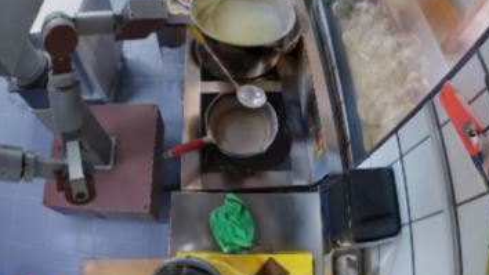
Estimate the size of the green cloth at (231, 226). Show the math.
Physical size ≈ 15.5 cm
Endpoints: (225, 199), (237, 249)
Apparent size = √((237 − 225)² + (249 − 199)²) = 51 px
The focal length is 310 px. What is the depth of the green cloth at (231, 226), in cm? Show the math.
Depth = focal length × physical size / apparent size = 310 × 15.5 / 51 = 94.2 cm
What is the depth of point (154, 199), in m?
1.513
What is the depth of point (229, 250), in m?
0.877
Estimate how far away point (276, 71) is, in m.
1.152
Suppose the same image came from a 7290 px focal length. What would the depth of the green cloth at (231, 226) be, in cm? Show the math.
Depth = focal length × physical size / apparent size = 7290 × 15.5 / 51 = 2215.6 cm
